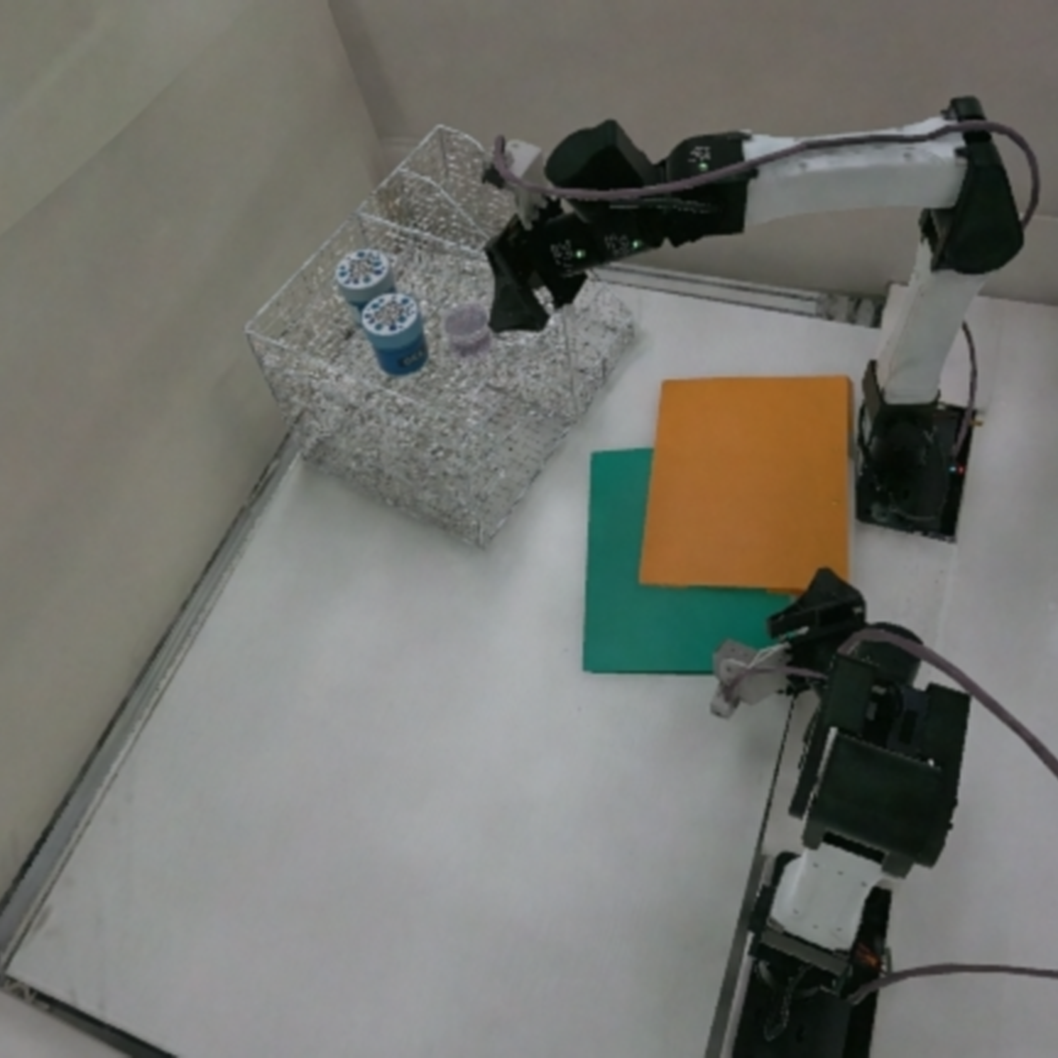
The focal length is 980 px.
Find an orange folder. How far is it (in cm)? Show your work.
Position in the image: (726, 498)
Edge pixels: (649, 487), (854, 484)
Size in the image = sqrt((854 - 649)^2 + (487 - 484)^2) = 205 px
True size: about 24.2 cm
Distance = focal length * true size / size in the image = 980 * 24.2 / 205 = 115.7 cm
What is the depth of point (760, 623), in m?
1.101
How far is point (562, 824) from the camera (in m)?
1.030
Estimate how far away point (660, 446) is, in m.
1.251
